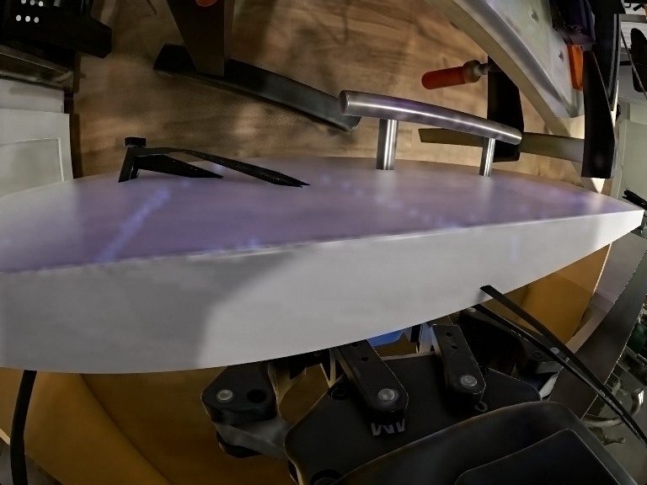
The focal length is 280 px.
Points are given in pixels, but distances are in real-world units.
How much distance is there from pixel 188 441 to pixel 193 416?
52 millimetres

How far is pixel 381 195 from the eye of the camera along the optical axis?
0.065 meters

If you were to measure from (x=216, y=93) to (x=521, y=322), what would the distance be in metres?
0.934

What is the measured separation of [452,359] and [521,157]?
1714mm

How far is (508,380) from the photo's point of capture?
72 mm

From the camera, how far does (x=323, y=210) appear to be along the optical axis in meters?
0.050

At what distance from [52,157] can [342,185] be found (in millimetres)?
803

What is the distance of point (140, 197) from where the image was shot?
0.062m

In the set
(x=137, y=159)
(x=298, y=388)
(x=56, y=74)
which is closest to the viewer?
(x=137, y=159)

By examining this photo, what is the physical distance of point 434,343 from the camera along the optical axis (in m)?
0.097

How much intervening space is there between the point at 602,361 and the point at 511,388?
17.8cm

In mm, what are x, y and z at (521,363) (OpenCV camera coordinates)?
(77, 47, 82)

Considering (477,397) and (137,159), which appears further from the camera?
(137,159)

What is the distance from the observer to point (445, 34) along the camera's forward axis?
34.38 inches

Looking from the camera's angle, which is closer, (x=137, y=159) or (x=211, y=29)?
(x=137, y=159)

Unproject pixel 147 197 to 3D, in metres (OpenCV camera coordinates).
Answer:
(-0.046, -0.012, 0.062)

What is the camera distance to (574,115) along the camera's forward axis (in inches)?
5.02

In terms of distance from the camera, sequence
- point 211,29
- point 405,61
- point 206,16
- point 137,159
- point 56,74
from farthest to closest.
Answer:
point 405,61
point 56,74
point 211,29
point 206,16
point 137,159

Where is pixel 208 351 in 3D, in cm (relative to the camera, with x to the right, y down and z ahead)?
(-1.7, 1.6, 3.6)

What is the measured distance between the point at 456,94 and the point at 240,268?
4.256ft

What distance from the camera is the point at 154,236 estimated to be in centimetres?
3.6

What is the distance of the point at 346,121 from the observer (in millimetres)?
815

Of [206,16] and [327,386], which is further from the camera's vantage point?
[206,16]
